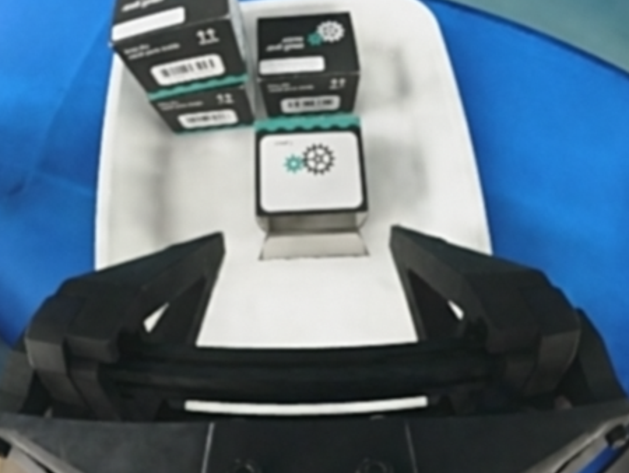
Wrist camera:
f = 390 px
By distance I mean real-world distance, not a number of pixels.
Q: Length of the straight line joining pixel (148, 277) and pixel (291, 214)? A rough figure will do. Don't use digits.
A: four inches
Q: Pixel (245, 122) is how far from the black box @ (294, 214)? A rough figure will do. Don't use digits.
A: three inches
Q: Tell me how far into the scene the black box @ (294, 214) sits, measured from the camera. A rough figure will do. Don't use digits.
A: eight inches
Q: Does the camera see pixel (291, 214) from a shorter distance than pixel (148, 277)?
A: no
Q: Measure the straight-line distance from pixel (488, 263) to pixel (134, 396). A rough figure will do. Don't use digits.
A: four inches
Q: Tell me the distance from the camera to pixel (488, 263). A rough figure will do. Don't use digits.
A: four inches
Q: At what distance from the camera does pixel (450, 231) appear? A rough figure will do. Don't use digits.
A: nine inches
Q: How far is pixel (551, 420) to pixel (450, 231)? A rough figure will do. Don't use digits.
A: seven inches
